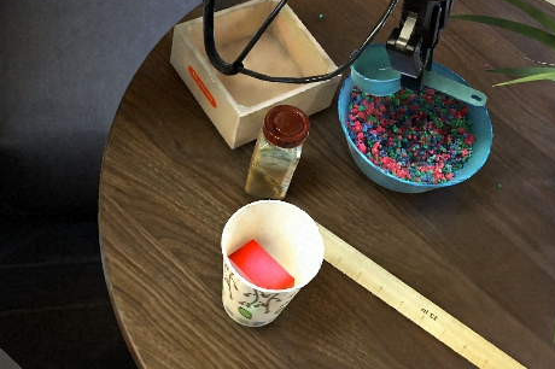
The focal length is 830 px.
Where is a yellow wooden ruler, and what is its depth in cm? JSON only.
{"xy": [334, 252], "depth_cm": 84.4}
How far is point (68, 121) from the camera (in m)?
1.587
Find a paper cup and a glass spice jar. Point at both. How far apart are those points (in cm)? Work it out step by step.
Paper cup: at (304, 255), depth ≈ 75.4 cm
Glass spice jar: at (278, 165), depth ≈ 81.3 cm
Difference across the image ≈ 8.6 cm
Depth difference = 81.3 − 75.4 = 5.9 cm
Total distance = √(difference across the image² + depth difference²) = √(8.6² + 5.9²) = 10.4 cm
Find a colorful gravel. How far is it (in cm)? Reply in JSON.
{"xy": [414, 103], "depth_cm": 93.2}
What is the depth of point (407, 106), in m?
0.930
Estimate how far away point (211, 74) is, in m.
0.852
